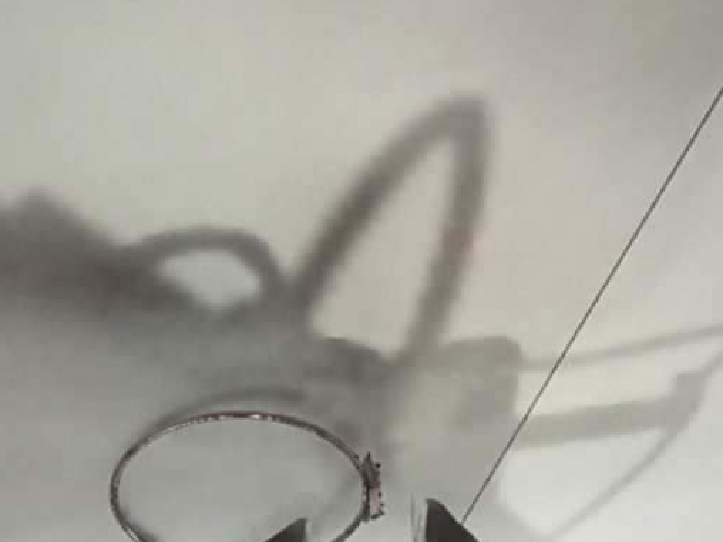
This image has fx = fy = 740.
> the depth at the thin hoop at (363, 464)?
15.3 centimeters
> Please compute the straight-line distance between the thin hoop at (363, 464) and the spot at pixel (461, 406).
2.4 centimeters
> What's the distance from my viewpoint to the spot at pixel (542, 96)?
11.6 centimeters
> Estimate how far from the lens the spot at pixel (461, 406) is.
15.9 centimeters
